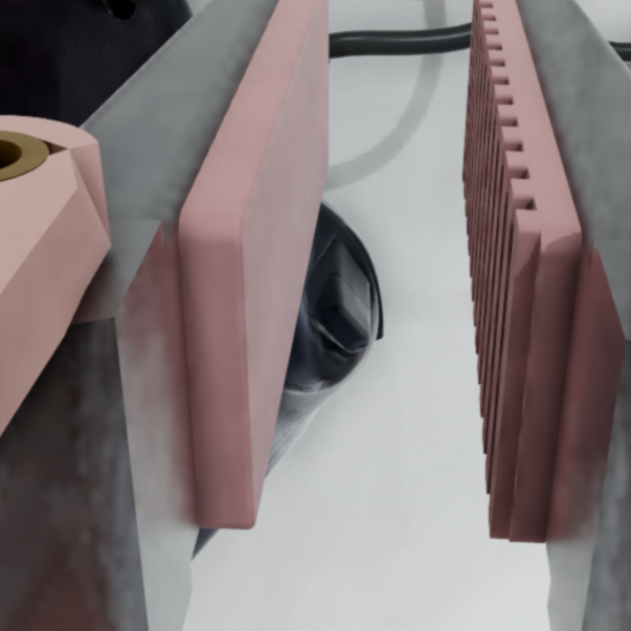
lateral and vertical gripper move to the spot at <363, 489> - left: 0.9 cm; down: 11.4 cm
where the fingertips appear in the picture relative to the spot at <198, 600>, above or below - above
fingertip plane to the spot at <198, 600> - 7.3 cm
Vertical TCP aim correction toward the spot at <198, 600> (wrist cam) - down
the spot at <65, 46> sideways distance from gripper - left: 5.1 cm
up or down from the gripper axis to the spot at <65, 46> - down
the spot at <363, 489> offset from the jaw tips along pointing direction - 8.5 cm
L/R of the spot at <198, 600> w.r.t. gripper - left
